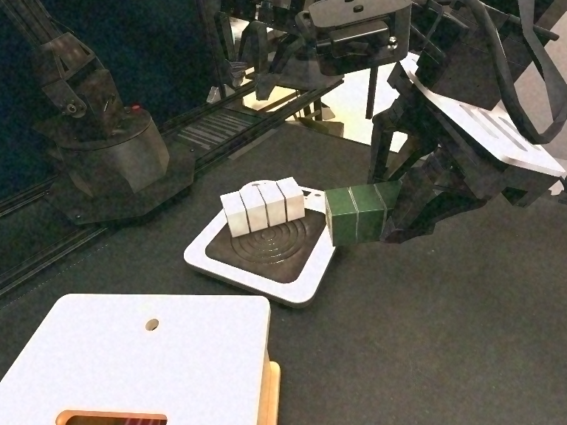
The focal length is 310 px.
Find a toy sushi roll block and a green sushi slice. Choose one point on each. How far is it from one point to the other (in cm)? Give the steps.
Toy sushi roll block: at (293, 205), depth ≈ 35.8 cm
Green sushi slice: at (370, 197), depth ≈ 26.2 cm
Offset in the image plane ≈ 6.1 cm
Depth offset = 35.8 − 26.2 = 9.6 cm
Straight-line distance = √(offset in the image plane² + depth offset²) = √(6.1² + 9.6²) = 11.4 cm
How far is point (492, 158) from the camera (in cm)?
15.9
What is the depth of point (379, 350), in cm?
28.5
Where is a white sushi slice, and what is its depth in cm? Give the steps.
Pixel: (267, 190)
Opposite edges: (267, 183), (280, 224)
Size in the image = √((280 − 267)² + (224 − 183)²) = 43 px
Real size ≈ 5.0 cm
Depth = focal length × real size ÷ size in the image = 310 × 5.0 ÷ 43 = 36.0 cm
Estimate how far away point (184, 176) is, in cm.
45.4
